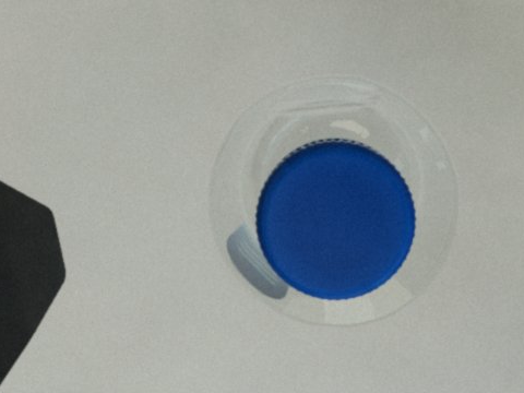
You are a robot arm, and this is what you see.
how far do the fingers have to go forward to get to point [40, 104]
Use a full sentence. To be level with point [40, 104], the gripper must still advance 6.9 inches.
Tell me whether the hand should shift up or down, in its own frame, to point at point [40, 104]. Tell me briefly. It's down in the gripper's frame.
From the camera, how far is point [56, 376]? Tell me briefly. Measured from the camera, point [56, 376] is 11.2 inches away.
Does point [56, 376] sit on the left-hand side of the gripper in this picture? yes
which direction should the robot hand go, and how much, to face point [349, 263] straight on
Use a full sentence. Lining up the fingers on point [349, 263] means moving them 0.2 inches right and 0.9 inches down.
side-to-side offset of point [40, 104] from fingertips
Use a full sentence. Laterally, point [40, 104] lies away from the gripper tips by 4.5 inches left.
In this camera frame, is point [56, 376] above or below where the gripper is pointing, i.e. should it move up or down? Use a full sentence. To be aimed dead at point [56, 376], I should move in my camera view down.
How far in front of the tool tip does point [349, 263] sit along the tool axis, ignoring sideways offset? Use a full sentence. Looking down the gripper's axis, the fingertips are behind point [349, 263] by 1.0 inches.
